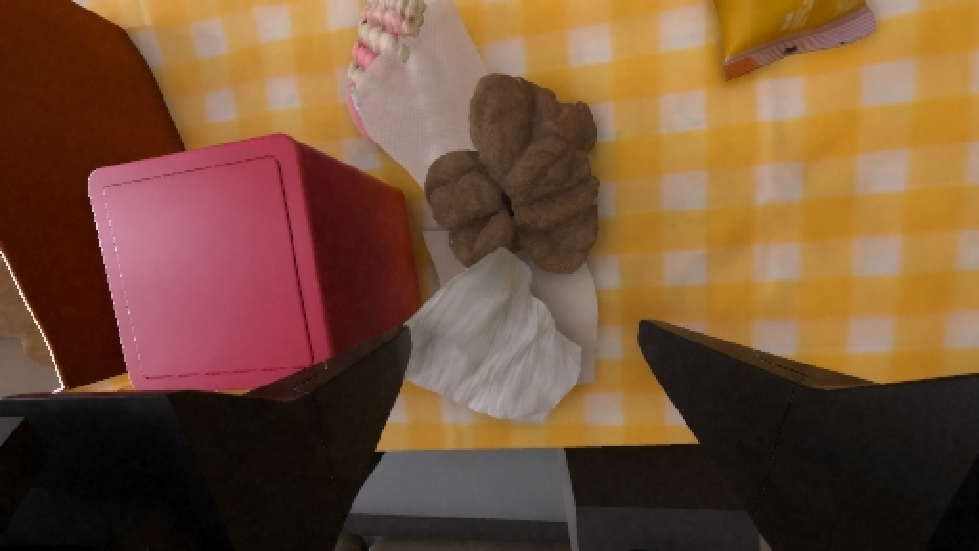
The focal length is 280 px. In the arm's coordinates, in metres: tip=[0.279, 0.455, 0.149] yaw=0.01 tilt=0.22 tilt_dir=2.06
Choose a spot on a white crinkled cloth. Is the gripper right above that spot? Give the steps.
White crinkled cloth: at (467, 351)
Going straight down, the gripper lands at: (524, 297)
Gap right in the picture: about -0.038 m
Gap up in the picture: about -0.032 m
Picture right, in the arm's axes = (cos(yaw), sin(yaw)) = (cos(0.01), sin(0.01)) = (1.000, 0.010)
Picture up, in the arm's axes = (-sin(yaw), cos(yaw)) = (-0.010, 1.000)
Move = gap right * picture right + gap up * picture up = -0.038 * (1.000, 0.010) + (-0.032) * (-0.010, 1.000) = (-0.038, -0.032) m
Target = tip + move = (0.279, 0.455) + (-0.038, -0.032) = (0.241, 0.423) m
Distance to move = sqrt((-0.038)^2 + (-0.032)^2) = 0.050 m
Lined up (within 0.02 m)? 0.050 >= 0.02, so no
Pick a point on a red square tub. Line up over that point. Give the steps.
Red square tub: at (373, 278)
Going straight down, the gripper lands at: (524, 297)
Gap right in the picture: about -0.090 m
Gap up in the picture: about 0.019 m
Picture right, in the arm's axes = (cos(yaw), sin(yaw)) = (cos(0.01), sin(0.01)) = (1.000, 0.010)
Picture up, in the arm's axes = (-sin(yaw), cos(yaw)) = (-0.010, 1.000)
Move = gap right * picture right + gap up * picture up = -0.090 * (1.000, 0.010) + 0.019 * (-0.010, 1.000) = (-0.090, 0.018) m
Target = tip + move = (0.279, 0.455) + (-0.090, 0.018) = (0.189, 0.473) m
Distance to move = sqrt((-0.090)^2 + 0.018^2) = 0.092 m
Already lined up (within 0.02 m)? 0.092 >= 0.02, so no
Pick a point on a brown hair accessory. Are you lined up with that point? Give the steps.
Brown hair accessory: at (532, 159)
Going straight down, the gripper lands at: (524, 297)
Gap right in the picture: about 0.007 m
Gap up in the picture: about 0.085 m
Picture right, in the arm's axes = (cos(yaw), sin(yaw)) = (cos(0.01), sin(0.01)) = (1.000, 0.010)
Picture up, in the arm's axes = (-sin(yaw), cos(yaw)) = (-0.010, 1.000)
Move = gap right * picture right + gap up * picture up = 0.007 * (1.000, 0.010) + 0.085 * (-0.010, 1.000) = (0.006, 0.085) m
Target = tip + move = (0.279, 0.455) + (0.006, 0.085) = (0.285, 0.540) m
Distance to move = sqrt(0.006^2 + 0.085^2) = 0.085 m
Lined up (within 0.02 m)? 0.085 >= 0.02, so no
